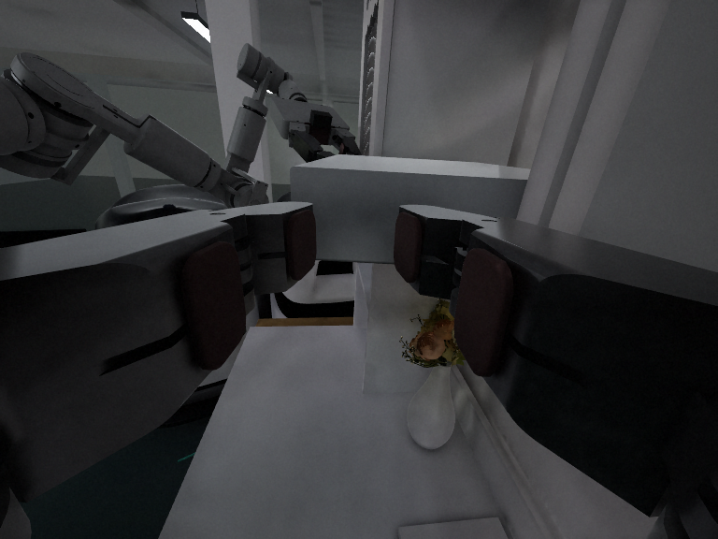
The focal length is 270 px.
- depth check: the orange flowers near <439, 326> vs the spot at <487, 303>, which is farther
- the orange flowers near <439, 326>
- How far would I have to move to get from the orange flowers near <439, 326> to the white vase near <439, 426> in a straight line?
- 22 centimeters
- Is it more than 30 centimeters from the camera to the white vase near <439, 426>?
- yes
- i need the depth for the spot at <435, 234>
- 11 centimeters
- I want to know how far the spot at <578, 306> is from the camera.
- 5 centimeters
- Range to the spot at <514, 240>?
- 7 centimeters
